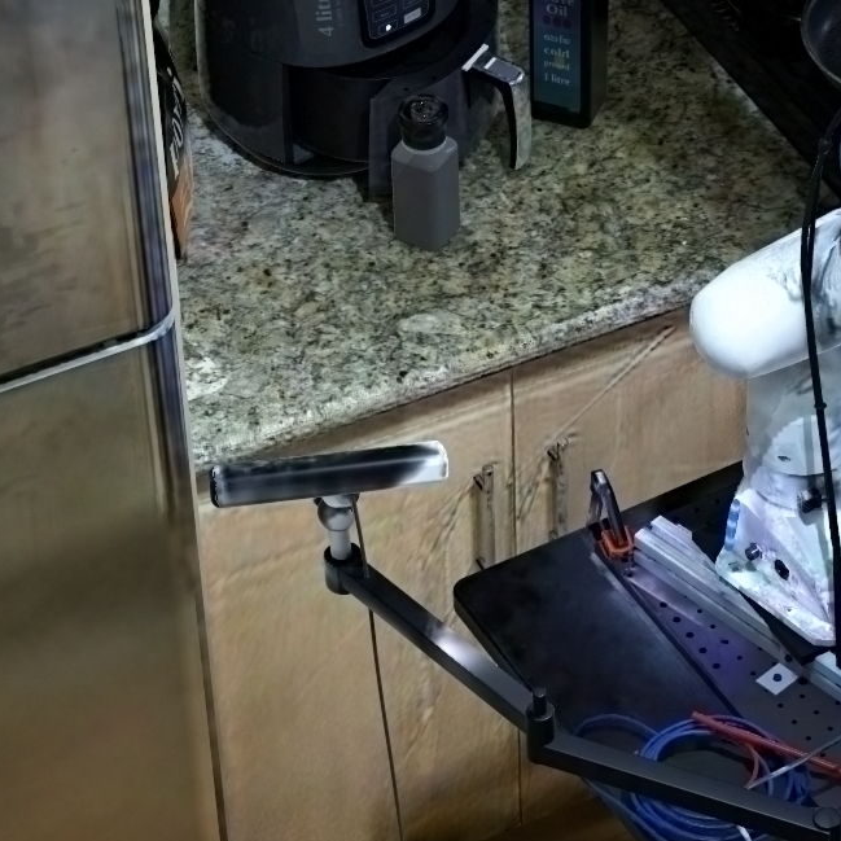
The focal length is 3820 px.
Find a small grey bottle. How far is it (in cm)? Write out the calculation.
Position in the image: (428, 213)
Edge pixels: (392, 195), (458, 193)
Size in pixels = √((458 − 392)² + (195 − 193)²) = 66 px
Actual size ≈ 7.3 cm
Distance = focal length × actual size ÷ size in pixels = 3820 × 7.3 ÷ 66 = 422.5 cm
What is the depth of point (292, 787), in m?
4.420
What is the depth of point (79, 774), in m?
3.972
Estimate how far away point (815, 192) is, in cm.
346.7
